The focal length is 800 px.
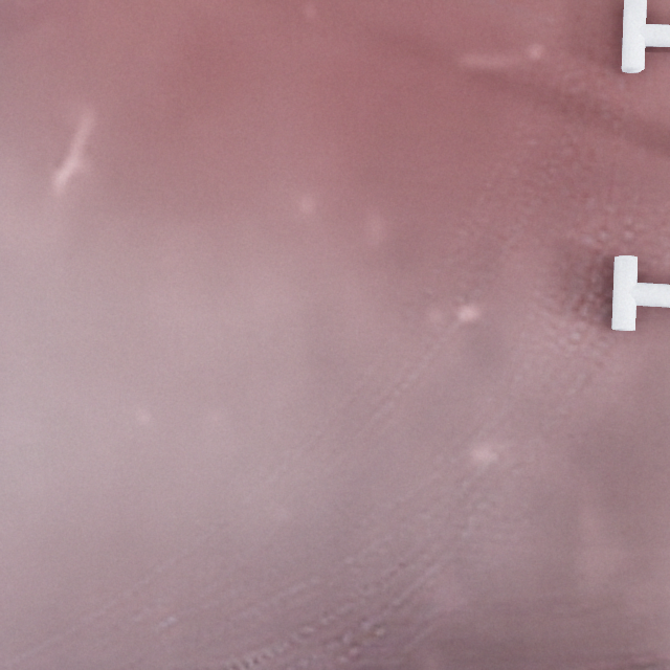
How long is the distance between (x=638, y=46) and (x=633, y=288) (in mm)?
48

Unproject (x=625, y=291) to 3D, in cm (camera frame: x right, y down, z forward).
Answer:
(5.6, -0.8, 15.3)

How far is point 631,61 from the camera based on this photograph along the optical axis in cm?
15.7

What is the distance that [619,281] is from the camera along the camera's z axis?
0.154 m

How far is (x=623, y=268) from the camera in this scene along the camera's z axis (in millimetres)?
154

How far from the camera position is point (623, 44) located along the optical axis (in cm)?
15.9

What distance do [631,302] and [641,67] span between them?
0.047m

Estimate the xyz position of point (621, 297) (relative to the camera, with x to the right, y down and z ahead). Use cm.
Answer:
(5.5, -0.7, 15.3)

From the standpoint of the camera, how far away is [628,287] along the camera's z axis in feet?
0.502

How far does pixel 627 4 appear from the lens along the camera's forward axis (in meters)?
0.159

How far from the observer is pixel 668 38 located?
15.7 cm

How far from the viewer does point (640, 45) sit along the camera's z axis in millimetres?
157

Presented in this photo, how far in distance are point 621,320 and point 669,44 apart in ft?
0.184

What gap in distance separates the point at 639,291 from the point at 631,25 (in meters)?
0.053

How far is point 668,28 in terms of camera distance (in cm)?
15.7

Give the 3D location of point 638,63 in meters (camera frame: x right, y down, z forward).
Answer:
(0.059, -0.053, 0.157)
